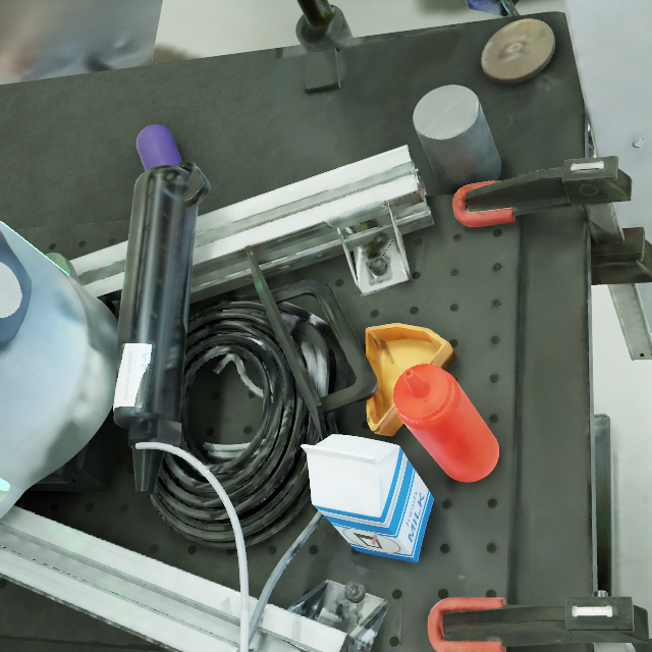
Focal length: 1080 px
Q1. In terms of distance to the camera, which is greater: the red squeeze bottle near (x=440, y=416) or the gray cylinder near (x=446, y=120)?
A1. The gray cylinder

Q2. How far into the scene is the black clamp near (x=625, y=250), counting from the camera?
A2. Approx. 69.3 cm

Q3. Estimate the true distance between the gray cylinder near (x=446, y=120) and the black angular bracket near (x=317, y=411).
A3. Approx. 20.8 cm

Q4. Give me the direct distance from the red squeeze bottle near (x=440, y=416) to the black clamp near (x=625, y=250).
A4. Approx. 22.6 cm

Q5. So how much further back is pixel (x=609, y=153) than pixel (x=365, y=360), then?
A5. Approx. 12.0 cm

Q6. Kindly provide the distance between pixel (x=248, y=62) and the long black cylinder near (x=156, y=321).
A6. Approx. 29.4 cm

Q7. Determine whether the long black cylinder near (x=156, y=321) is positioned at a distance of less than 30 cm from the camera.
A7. Nope

